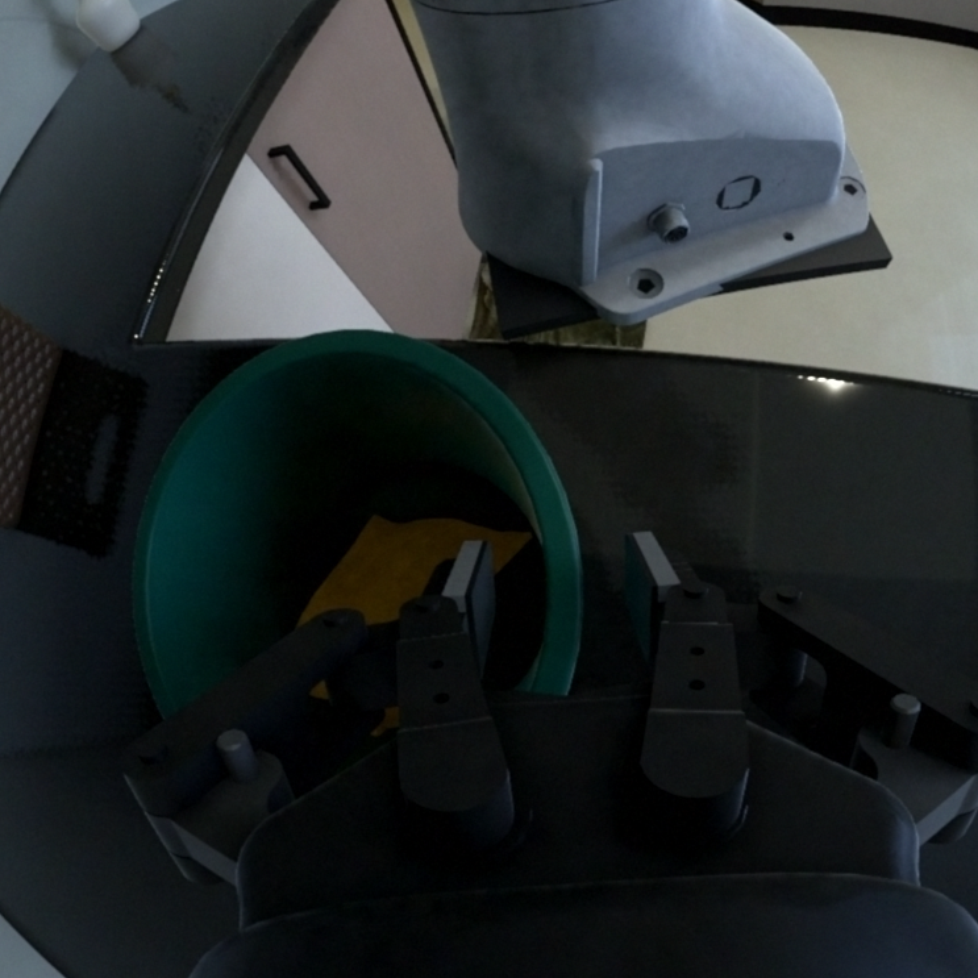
**Question:** Say how the jaws should travel, in their own frame, to arrive at point (x=639, y=231). I need it in inches.
**Answer:** Right by 1.5 inches, up by 4.4 inches, forward by 4.1 inches.

**Question:** Give the fingertip-relative position of point (x=658, y=63), gripper frame. I need it in inches.
**Answer:** Right by 1.4 inches, up by 6.3 inches, forward by 1.6 inches.

